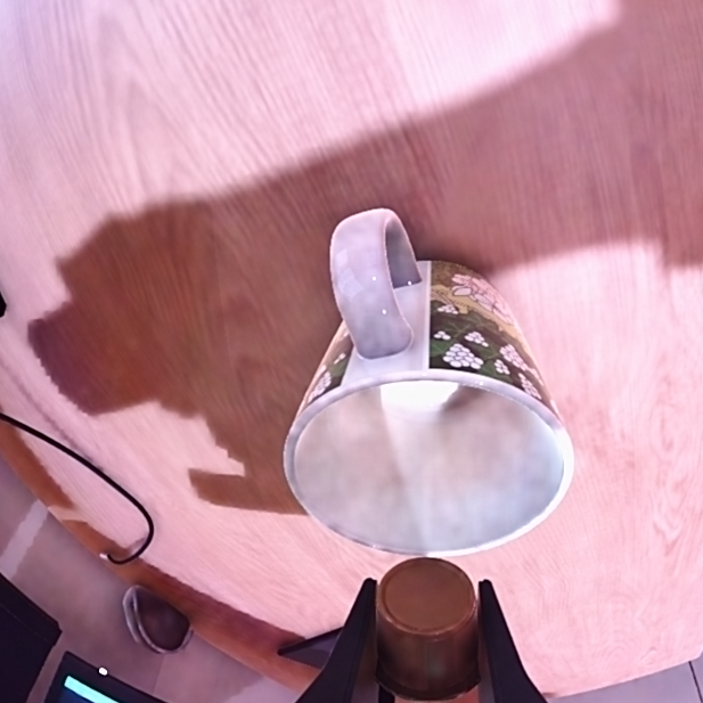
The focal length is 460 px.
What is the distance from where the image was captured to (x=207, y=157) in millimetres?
162

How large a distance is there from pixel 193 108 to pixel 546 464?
17.7 centimetres

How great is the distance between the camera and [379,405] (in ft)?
0.638

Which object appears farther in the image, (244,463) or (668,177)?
(244,463)

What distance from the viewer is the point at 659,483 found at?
0.226m

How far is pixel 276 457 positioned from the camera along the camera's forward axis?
0.248 m

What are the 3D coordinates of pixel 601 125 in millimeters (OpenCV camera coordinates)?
(86, -79, 130)

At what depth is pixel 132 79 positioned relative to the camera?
0.486 feet

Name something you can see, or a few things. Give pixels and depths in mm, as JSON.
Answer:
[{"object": "brown coffee capsule", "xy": [426, 654], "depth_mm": 78}, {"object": "floral coffee cup", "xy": [408, 375], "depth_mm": 104}]

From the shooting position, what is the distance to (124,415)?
0.835ft

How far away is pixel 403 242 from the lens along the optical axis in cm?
14.1

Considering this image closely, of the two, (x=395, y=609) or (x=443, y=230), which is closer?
(x=395, y=609)

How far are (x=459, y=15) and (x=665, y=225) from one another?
11.3cm

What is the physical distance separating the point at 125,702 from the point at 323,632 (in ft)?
0.682

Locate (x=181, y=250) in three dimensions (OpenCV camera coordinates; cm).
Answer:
(-7.4, -4.1, 18.6)

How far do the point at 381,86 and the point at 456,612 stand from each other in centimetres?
15.3

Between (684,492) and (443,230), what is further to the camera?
(684,492)

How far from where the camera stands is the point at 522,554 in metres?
0.276
